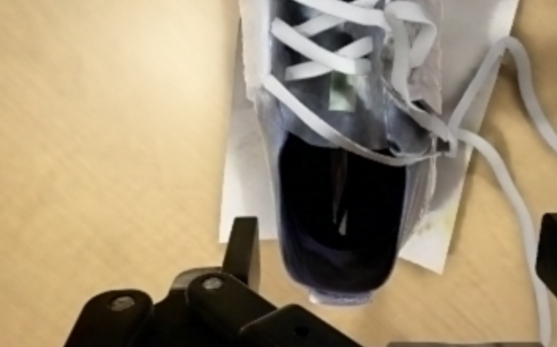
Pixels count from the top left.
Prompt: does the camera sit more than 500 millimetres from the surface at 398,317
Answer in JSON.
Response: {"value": false}

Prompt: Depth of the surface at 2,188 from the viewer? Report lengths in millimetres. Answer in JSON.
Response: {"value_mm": 342}

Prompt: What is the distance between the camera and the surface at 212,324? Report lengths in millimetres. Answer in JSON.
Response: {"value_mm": 103}

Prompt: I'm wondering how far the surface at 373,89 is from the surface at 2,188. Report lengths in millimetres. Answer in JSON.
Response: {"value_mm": 276}

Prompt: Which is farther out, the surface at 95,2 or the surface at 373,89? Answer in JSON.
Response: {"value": "surface at 95,2"}

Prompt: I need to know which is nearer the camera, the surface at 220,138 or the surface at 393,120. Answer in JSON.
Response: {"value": "surface at 393,120"}

